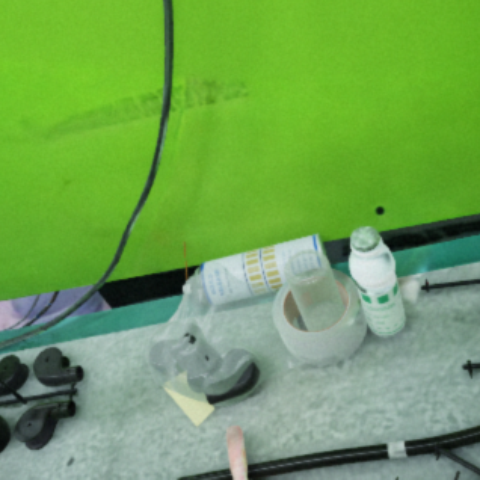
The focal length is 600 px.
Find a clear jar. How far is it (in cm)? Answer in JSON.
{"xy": [322, 286], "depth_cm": 65.4}
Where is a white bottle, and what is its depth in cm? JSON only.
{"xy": [385, 322], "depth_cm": 67.1}
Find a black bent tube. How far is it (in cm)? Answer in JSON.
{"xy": [254, 468], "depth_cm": 61.7}
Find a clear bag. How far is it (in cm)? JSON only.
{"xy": [219, 307], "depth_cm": 74.2}
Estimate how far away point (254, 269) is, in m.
0.780
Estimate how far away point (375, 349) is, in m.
0.690
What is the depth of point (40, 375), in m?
0.772
